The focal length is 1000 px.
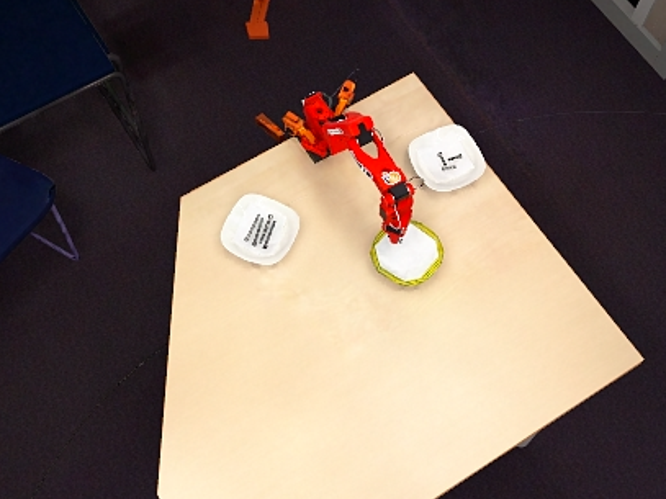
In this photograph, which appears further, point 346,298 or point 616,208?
point 616,208

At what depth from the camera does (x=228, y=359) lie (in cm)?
195.9

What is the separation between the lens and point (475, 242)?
208.2 cm

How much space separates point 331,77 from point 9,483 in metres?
1.51

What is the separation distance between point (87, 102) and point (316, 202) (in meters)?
1.24

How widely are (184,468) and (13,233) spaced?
2.683 ft

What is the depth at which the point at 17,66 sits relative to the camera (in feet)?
8.18

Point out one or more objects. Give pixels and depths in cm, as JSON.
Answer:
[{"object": "white plate", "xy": [473, 151], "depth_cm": 214.9}]

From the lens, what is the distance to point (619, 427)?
2.68 metres

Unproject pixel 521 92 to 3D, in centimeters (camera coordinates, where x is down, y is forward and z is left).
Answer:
(-48.7, 311.4, -58.4)

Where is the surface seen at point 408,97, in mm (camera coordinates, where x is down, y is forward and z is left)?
(-338, 2227, -167)

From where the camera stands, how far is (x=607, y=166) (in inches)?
118.61

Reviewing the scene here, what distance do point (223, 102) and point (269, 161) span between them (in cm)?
97.6

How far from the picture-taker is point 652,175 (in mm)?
3003

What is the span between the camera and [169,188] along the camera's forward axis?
2.94 m

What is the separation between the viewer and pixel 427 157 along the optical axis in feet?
7.05

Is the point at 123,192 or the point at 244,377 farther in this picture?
the point at 123,192

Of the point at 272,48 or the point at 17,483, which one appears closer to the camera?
the point at 17,483
